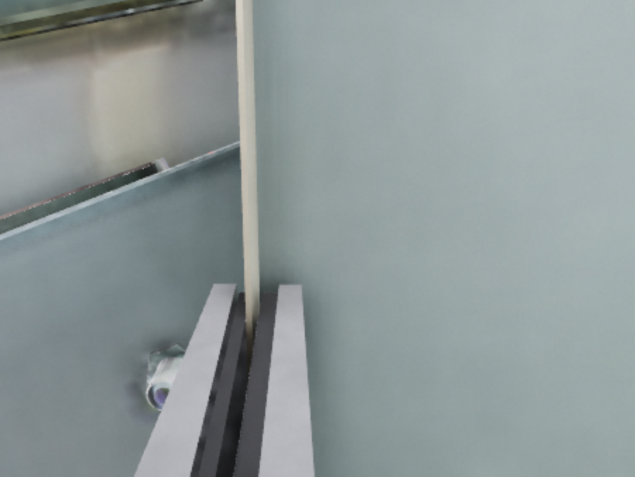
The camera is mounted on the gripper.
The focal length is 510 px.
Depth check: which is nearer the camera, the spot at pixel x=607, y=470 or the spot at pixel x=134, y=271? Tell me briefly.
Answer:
The nearer one is the spot at pixel x=607, y=470.
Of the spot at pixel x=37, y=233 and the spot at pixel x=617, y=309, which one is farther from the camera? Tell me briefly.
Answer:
It's the spot at pixel x=37, y=233.
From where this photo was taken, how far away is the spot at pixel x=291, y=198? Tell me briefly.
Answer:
That's 0.093 m.
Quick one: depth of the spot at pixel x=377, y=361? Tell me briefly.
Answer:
Roughly 0.101 m.
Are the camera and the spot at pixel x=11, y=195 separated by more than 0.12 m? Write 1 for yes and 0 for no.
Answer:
1
